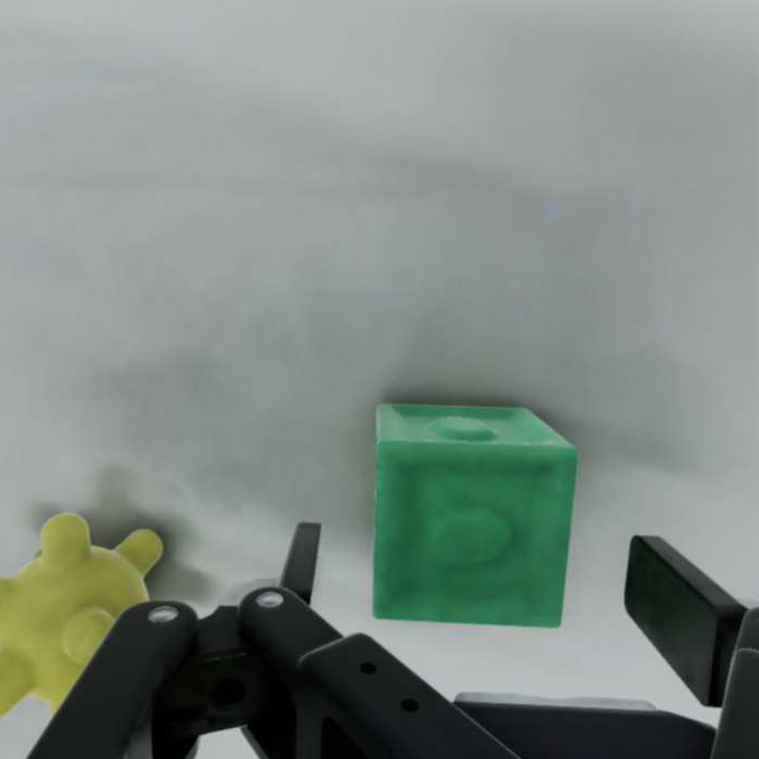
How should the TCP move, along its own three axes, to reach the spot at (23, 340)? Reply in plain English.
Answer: 15.4 cm to the left, 5.1 cm up and 5.6 cm forward, relative to the hand.
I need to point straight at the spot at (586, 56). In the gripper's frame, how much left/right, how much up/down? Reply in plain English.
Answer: The alignment correction needed for the spot at (586, 56) in the gripper frame is 4.3 cm to the right and 14.4 cm up.
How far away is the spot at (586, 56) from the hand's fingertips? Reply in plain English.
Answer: It measures 15.9 cm.
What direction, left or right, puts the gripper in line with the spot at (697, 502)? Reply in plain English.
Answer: Right.
